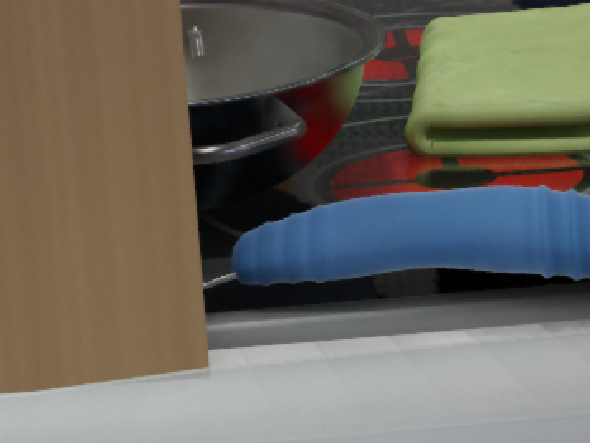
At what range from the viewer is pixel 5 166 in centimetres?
46.6

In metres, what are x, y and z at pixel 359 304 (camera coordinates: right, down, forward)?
(0.011, 0.015, 0.497)

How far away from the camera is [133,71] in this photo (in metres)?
0.463

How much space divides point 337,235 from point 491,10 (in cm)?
24.2

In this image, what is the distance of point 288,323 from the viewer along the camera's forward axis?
493mm

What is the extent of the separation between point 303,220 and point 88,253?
44mm

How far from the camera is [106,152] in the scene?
466 millimetres

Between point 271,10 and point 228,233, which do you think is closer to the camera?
point 228,233

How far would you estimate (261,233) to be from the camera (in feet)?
1.624

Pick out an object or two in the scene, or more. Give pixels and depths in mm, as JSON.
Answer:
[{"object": "fork", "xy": [385, 242], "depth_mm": 487}, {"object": "green cloth", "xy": [561, 81], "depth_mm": 601}]

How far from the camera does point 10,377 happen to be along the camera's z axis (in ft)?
1.562

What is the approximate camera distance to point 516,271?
490 millimetres

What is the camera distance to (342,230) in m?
0.489

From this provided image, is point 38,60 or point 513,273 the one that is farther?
point 513,273

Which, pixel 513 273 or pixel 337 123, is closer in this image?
pixel 513 273

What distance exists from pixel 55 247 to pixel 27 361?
21 millimetres

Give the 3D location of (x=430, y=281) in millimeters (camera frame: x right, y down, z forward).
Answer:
(24, 11, 508)

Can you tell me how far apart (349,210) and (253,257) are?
1.9 centimetres
